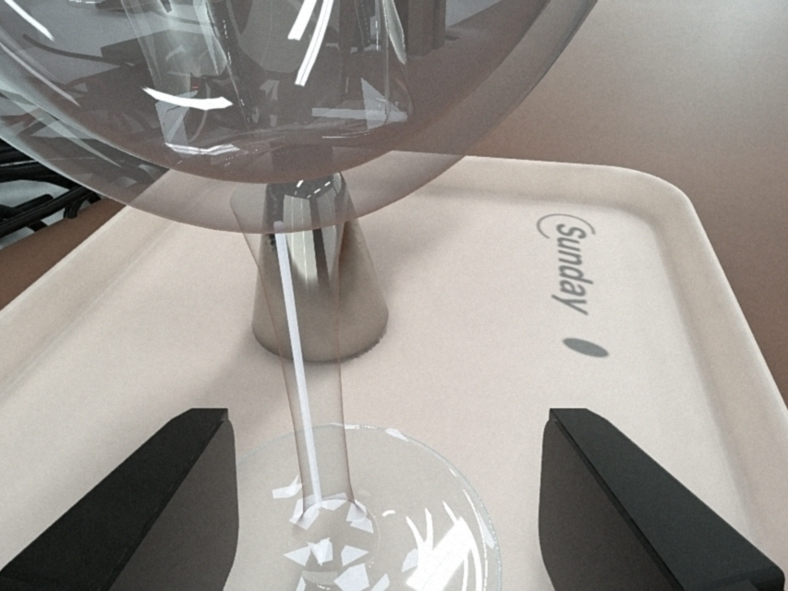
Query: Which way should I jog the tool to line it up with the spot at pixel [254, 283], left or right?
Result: left
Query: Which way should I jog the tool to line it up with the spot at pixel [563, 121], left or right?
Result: right
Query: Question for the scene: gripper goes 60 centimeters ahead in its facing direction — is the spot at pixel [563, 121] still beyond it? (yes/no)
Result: no
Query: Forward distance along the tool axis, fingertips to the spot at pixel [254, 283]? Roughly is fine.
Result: 13 centimeters forward.
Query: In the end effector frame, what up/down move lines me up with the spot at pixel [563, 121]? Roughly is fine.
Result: Jog 8 centimeters up.
